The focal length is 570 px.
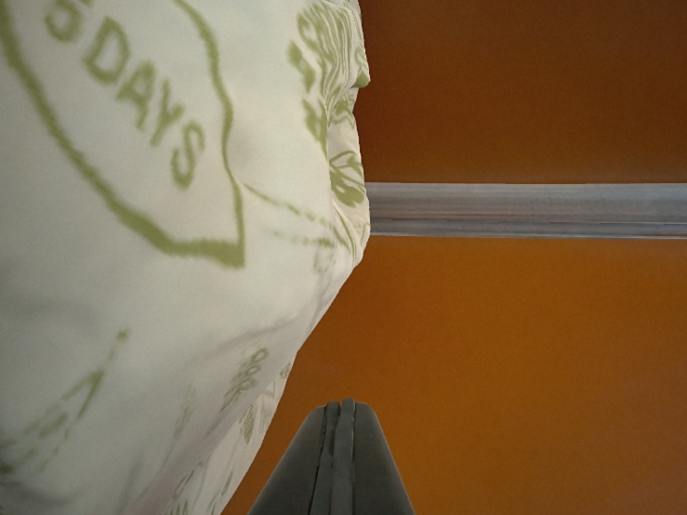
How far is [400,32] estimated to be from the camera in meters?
0.475

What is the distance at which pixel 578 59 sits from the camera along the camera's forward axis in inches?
18.29

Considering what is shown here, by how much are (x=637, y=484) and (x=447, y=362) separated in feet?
0.530

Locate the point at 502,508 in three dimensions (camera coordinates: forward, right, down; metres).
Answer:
(0.384, 0.109, 0.172)

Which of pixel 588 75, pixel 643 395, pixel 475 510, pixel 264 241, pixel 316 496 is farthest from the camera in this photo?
pixel 588 75

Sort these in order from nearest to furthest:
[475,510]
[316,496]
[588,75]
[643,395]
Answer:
[316,496]
[475,510]
[643,395]
[588,75]

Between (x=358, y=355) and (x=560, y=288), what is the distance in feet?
0.641

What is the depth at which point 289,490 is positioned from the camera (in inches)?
2.50

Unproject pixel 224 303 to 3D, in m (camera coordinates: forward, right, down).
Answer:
(0.092, -0.019, 0.007)

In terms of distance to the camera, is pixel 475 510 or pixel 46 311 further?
pixel 475 510

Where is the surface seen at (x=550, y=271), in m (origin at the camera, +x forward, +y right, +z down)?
(0.530, 0.196, 0.014)

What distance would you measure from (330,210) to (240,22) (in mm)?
36

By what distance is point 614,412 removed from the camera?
1.385ft

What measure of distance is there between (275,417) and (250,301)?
38.2 cm

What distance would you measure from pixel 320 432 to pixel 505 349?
42.3 centimetres

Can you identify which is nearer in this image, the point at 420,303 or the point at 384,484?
the point at 384,484

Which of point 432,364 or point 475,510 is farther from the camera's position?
point 432,364

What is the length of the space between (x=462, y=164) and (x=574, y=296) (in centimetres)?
16.5

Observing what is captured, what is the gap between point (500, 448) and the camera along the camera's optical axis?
415 millimetres

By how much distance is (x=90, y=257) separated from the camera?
70 millimetres

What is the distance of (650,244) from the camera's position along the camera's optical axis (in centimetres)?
53.7

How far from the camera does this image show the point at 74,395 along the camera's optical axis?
0.235ft

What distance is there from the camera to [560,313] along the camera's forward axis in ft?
1.620
